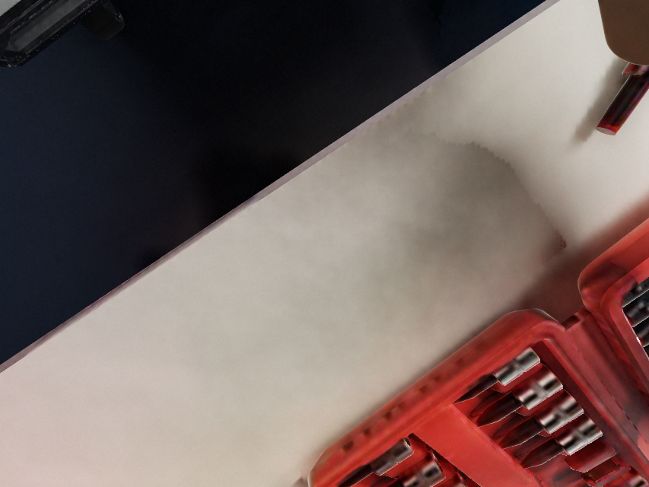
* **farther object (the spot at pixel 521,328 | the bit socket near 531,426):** bit socket near 531,426
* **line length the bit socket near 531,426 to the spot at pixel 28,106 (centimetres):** 94
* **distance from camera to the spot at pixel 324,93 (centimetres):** 81
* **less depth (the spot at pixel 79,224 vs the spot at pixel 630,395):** spot at pixel 630,395
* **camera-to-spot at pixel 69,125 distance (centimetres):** 73
